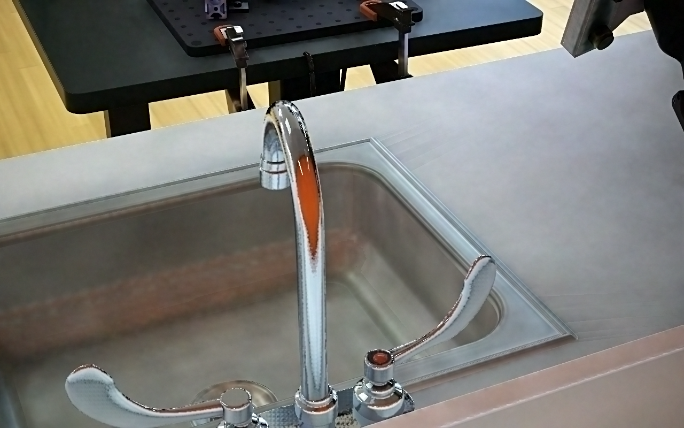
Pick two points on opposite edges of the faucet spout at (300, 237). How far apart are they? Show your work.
Real size: about 17.7 cm
Endpoints: (273, 102), (328, 374)
Apparent size = sqrt((328 - 273)^2 + (374 - 102)^2) = 278 px
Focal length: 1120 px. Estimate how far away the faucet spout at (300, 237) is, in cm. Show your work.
Depth = focal length * real size / apparent size = 1120 * 17.7 / 278 = 71.3 cm
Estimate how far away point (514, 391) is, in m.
0.66
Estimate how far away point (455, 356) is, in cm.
85.1
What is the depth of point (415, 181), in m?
1.07
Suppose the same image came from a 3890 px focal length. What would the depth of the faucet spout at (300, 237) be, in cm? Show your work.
Depth = focal length * real size / apparent size = 3890 * 17.7 / 278 = 247.7 cm
